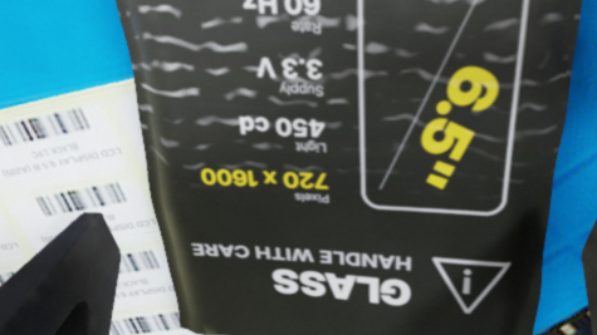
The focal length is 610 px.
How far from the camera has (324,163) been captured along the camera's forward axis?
126 millimetres

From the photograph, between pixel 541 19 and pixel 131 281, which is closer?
pixel 541 19

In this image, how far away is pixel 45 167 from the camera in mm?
154

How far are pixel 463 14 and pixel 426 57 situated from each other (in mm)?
10

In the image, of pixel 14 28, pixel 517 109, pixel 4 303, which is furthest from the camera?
pixel 14 28

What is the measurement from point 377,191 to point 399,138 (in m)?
0.01

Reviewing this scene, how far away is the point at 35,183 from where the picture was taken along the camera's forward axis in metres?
0.16

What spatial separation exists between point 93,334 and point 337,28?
69mm

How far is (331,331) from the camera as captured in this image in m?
0.15

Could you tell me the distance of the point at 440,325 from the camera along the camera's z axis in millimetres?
140

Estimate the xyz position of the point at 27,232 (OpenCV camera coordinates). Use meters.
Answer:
(-0.070, 0.017, 0.166)

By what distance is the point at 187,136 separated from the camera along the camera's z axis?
12.9 centimetres

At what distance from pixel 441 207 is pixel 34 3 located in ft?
0.32

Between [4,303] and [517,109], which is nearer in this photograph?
[4,303]

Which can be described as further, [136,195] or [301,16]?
[136,195]

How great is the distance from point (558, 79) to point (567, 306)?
0.06 m

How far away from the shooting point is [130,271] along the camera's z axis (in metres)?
0.17

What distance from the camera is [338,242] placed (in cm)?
13.6

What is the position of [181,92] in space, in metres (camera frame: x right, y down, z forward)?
(-0.023, -0.015, 0.125)

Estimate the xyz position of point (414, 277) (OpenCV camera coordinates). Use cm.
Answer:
(2.6, 2.5, 13.5)

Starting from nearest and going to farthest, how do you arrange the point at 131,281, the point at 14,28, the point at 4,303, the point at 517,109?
the point at 4,303
the point at 517,109
the point at 14,28
the point at 131,281

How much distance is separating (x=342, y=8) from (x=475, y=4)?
0.02 metres

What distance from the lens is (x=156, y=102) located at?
0.423ft
